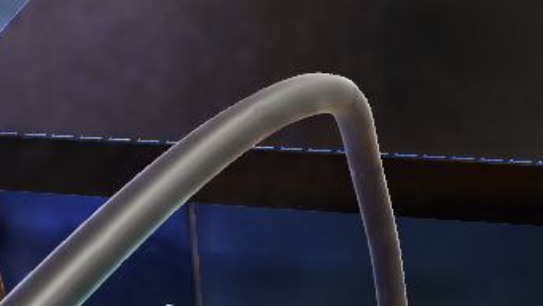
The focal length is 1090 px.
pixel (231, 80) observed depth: 352 millimeters
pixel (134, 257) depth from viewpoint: 359 millimeters
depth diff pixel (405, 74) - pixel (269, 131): 182 millimeters
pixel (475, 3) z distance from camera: 398 millimeters
